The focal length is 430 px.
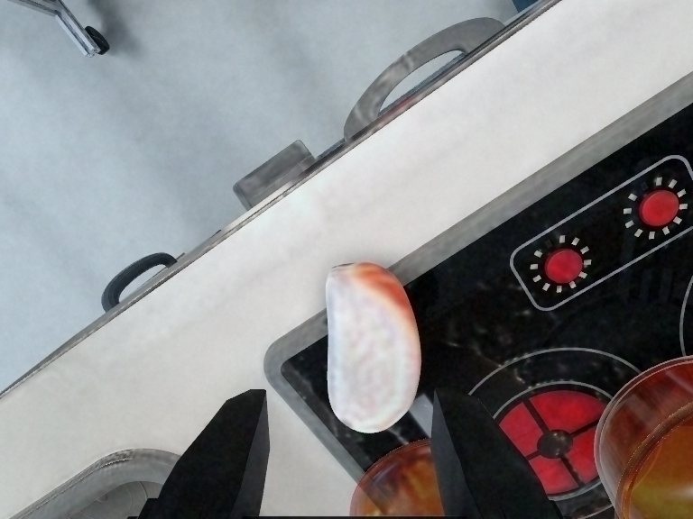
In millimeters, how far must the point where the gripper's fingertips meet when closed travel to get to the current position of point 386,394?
26

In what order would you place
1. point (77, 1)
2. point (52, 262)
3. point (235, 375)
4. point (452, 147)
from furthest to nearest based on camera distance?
point (52, 262) > point (77, 1) > point (235, 375) > point (452, 147)

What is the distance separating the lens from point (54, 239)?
82.4cm

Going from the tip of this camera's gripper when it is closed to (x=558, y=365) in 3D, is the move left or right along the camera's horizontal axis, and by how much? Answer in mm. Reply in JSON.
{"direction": "right", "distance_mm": 83}

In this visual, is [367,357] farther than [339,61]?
No

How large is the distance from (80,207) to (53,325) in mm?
265

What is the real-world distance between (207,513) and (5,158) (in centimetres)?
93.7

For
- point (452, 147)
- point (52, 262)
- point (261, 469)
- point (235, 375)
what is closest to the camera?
point (261, 469)

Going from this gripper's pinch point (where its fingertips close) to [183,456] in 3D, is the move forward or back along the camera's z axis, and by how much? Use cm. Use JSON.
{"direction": "back", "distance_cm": 3.1}

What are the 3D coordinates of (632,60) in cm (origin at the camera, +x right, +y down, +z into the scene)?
(9.4, -6.5, 14.1)

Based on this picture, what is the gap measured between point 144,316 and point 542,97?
0.166 metres

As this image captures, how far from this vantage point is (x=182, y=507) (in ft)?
0.294

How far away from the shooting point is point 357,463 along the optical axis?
185mm

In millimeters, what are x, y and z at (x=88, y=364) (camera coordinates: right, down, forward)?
(-106, 43, 176)

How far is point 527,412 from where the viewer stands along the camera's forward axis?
6.97 inches

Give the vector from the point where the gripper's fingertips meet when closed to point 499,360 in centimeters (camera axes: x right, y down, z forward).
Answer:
(5.9, -1.1, 3.6)

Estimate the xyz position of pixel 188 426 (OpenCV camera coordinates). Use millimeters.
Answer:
(-68, 72, 185)

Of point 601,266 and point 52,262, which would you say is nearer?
point 601,266

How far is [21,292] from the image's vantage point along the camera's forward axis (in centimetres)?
85.8

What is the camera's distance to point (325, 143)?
76.8 cm

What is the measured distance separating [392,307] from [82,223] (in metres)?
0.848

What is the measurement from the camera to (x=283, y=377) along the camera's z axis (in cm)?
17.3

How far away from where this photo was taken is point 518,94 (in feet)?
0.473

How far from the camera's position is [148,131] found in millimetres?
763

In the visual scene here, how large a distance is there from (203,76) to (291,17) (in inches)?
6.98

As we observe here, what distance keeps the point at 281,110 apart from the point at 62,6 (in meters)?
0.348

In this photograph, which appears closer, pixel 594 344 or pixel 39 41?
pixel 594 344
